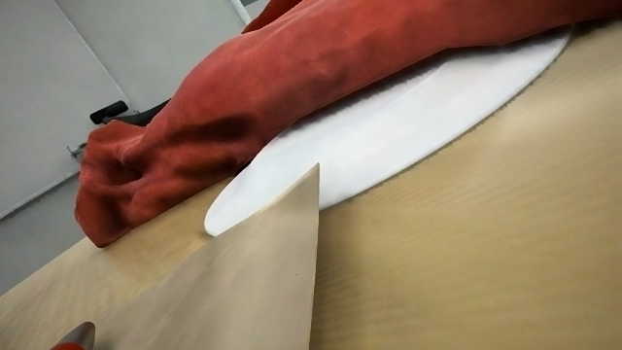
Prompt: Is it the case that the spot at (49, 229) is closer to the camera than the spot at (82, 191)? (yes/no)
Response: no

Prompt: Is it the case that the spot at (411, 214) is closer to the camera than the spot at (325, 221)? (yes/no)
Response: yes

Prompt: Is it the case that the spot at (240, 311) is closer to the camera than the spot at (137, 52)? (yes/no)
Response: yes

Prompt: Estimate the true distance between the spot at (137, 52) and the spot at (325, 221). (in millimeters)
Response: around 1847mm

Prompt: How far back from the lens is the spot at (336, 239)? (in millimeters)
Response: around 96mm

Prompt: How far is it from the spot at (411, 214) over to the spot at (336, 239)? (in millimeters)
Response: around 20mm

